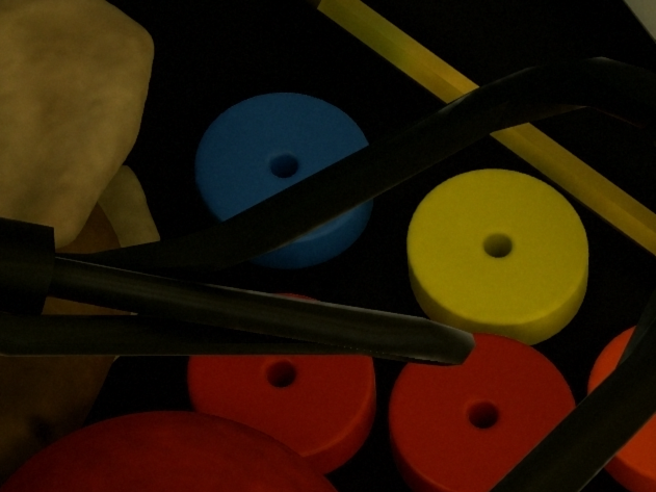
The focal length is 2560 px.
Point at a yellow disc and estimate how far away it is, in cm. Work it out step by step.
Pixel: (510, 260)
Edge pixels: (407, 234), (588, 272)
Apparent span = sqrt((588 - 407)**2 + (272 - 234)**2) = 185 px
Physical span ~ 3.6 cm
Distance = focal length * physical span / apparent span = 2560 * 3.6 / 185 = 49.8 cm
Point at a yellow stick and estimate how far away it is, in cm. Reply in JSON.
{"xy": [633, 216], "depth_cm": 50.4}
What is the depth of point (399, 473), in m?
0.485
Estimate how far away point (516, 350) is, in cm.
48.6
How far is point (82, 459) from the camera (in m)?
0.409
